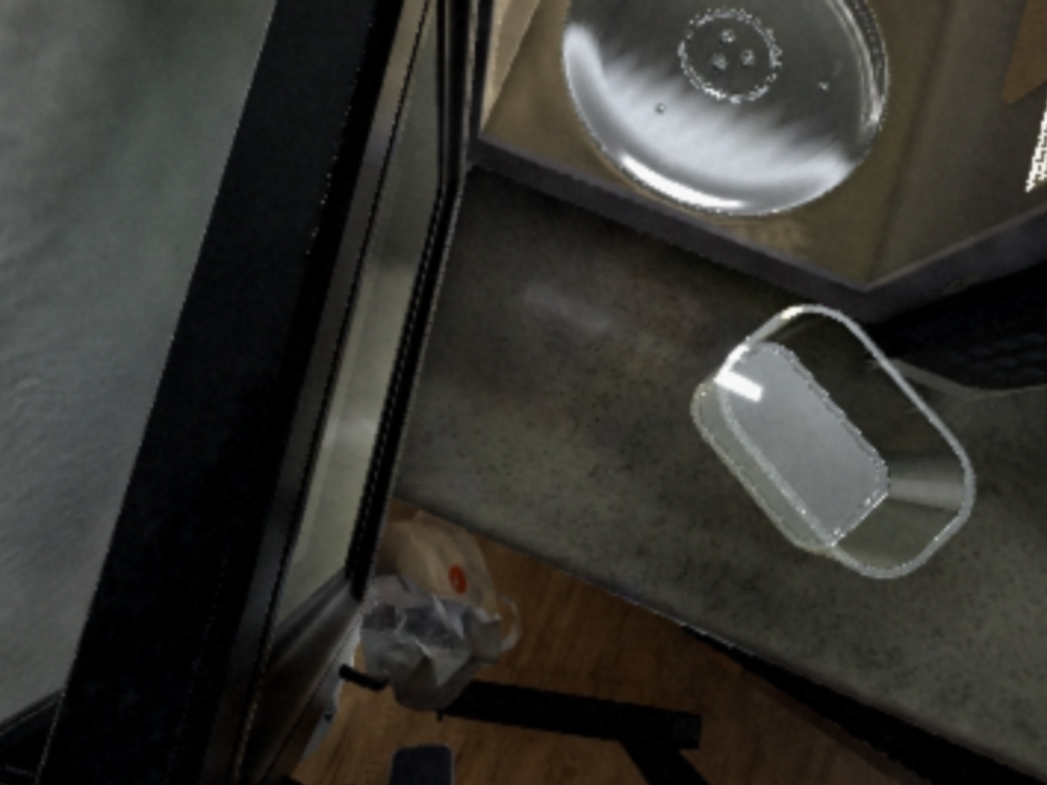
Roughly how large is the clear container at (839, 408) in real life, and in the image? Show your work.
Real size ≈ 20.1 cm
Opposite edges: (743, 339), (931, 557)
Apparent size = √((931 − 743)² + (557 − 339)²) = 288 px
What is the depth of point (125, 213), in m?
0.169
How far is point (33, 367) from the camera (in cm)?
16.0
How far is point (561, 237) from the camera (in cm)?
40.4
